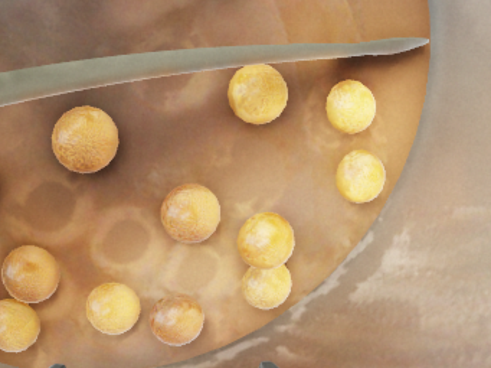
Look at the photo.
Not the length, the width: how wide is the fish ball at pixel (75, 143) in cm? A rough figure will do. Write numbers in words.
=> Three centimetres
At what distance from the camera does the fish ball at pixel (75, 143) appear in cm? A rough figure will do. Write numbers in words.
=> Seventeen centimetres
